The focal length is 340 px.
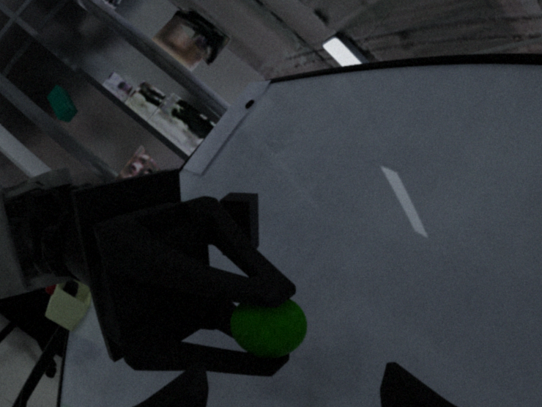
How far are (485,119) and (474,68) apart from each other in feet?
0.302

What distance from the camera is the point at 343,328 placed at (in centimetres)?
23.8

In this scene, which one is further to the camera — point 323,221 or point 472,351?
point 323,221

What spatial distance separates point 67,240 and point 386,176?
0.895 feet

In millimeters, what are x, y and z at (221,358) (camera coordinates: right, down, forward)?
(-21, 65, 129)

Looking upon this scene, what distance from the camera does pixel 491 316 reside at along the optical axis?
0.535 ft

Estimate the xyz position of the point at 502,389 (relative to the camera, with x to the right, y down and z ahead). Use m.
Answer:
(0.126, 0.098, 0.131)

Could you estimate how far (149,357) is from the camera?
0.138m

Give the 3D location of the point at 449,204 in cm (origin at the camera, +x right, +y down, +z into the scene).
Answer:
(13.8, 0.0, 23.6)

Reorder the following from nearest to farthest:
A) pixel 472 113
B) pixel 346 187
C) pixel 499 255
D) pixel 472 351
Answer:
1. pixel 472 351
2. pixel 499 255
3. pixel 472 113
4. pixel 346 187

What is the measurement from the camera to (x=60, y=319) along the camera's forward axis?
727mm

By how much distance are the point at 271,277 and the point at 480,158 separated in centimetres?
21.4

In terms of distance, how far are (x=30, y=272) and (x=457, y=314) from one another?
1.088 ft

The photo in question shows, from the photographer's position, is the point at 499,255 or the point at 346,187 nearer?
the point at 499,255

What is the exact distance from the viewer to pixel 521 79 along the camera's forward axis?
245 millimetres

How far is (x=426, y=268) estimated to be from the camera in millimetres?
218

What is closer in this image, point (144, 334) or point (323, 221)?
point (144, 334)

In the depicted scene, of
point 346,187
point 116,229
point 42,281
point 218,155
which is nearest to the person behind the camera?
point 116,229

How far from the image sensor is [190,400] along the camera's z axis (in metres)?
0.084

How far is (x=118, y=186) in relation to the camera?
0.521 ft

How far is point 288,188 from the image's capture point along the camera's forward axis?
1.386ft

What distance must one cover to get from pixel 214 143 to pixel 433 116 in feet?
1.818

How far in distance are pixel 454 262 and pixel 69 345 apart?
2.895 ft
